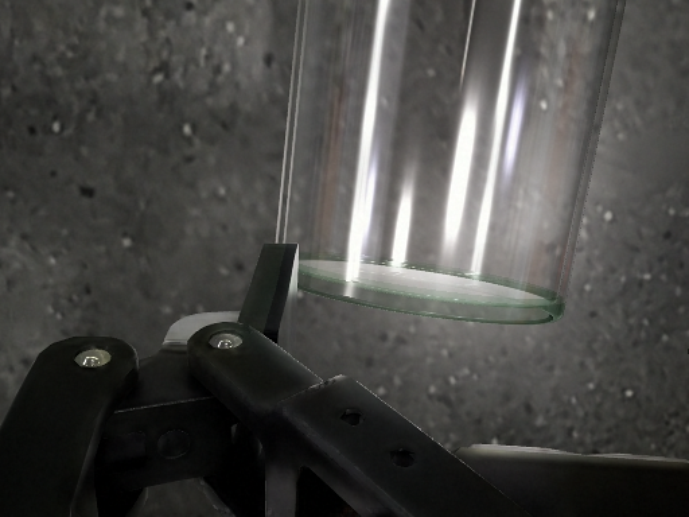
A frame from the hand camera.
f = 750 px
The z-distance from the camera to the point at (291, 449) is 3.6 inches.
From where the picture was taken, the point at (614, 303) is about 9.3 inches away.
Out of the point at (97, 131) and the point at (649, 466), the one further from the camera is the point at (97, 131).
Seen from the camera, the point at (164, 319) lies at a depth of 9.2 inches.
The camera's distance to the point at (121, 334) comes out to 9.2 inches.
